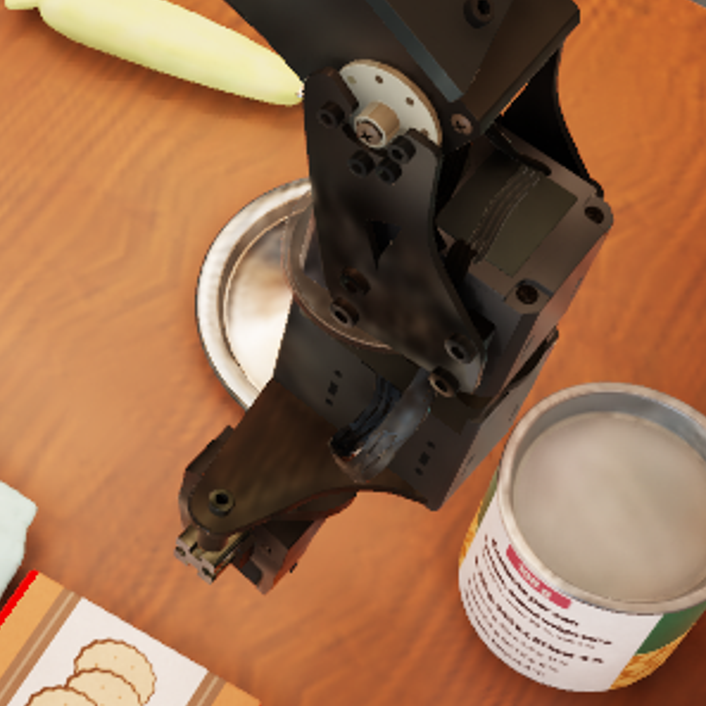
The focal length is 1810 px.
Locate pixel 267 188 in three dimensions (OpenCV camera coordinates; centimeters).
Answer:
(-2.7, -5.1, 56.8)

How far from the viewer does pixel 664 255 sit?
0.575m

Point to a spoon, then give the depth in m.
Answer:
[200,41], 0.574 m

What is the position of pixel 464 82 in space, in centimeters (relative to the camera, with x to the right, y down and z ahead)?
(1.7, -4.2, 28.6)

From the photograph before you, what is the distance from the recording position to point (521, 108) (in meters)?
0.338

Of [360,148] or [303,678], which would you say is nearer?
[360,148]

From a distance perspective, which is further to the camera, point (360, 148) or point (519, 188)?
point (519, 188)

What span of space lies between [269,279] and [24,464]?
0.312ft

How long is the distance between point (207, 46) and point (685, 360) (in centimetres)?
17.6

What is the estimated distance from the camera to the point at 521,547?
1.485 ft

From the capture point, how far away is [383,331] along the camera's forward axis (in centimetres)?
33.9

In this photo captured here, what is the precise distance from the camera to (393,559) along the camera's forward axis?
50.8cm

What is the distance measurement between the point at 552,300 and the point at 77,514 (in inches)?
8.44

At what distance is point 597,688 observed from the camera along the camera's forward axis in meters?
0.492

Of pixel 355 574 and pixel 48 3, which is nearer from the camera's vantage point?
pixel 355 574

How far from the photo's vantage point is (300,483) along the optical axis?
15.14 inches

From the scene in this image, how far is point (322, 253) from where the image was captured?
0.333 meters

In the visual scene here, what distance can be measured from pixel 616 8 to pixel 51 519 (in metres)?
0.266
